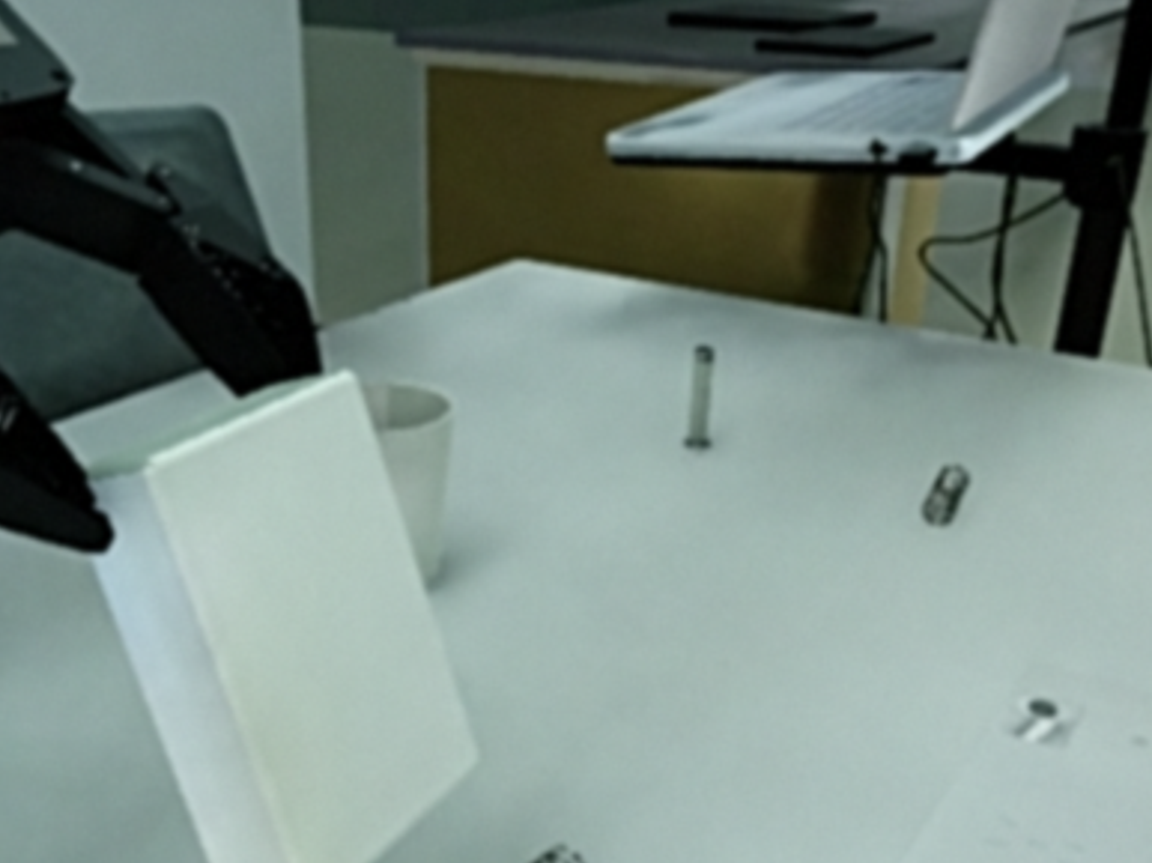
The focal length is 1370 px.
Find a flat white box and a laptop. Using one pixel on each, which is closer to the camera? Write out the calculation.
Flat white box: pixel (299, 619), depth ≈ 34.9 cm
Laptop: pixel (923, 123), depth ≈ 91.3 cm
Compare the depths: 34.9 < 91.3
Answer: flat white box
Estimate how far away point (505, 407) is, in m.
0.85
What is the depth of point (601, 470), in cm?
76.3
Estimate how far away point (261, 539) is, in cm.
34.0
